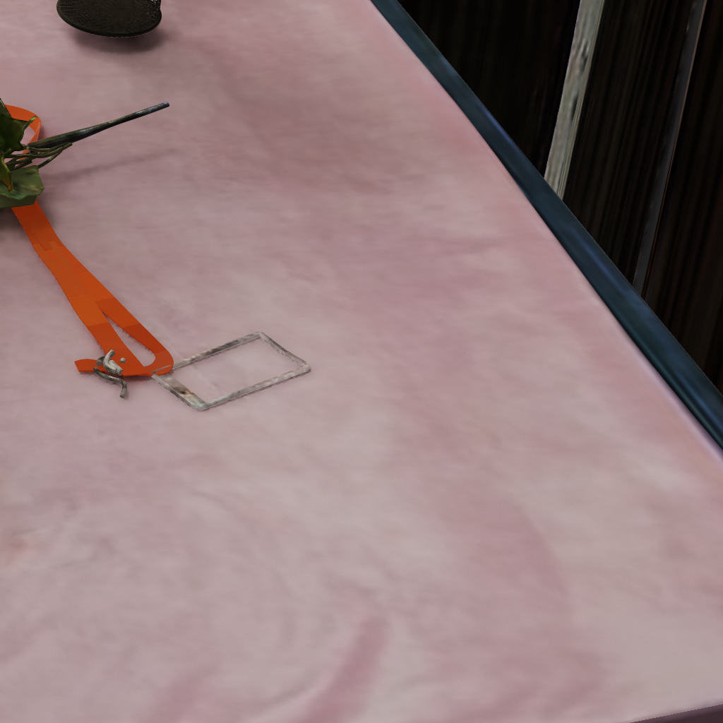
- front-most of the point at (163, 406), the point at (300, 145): the point at (163, 406)
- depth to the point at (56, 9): 2.15 metres
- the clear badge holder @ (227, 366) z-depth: 1.72 metres
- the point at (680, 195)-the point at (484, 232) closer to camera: the point at (484, 232)
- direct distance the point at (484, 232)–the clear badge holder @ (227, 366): 0.27 metres
